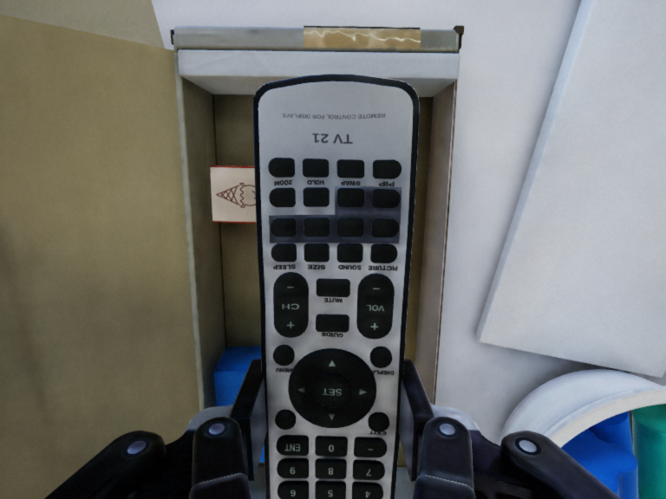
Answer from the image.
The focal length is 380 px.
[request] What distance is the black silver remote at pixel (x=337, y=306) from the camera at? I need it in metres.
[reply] Approximately 0.124 m.
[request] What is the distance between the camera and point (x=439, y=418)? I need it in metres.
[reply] Approximately 0.104 m.
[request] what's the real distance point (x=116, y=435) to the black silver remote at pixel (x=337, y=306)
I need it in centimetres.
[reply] Approximately 12.1 cm.
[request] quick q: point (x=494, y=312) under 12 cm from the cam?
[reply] No.
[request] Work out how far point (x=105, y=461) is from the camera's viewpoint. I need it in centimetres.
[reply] Approximately 9.0 cm.
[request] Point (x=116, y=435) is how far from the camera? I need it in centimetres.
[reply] Approximately 16.4 cm.
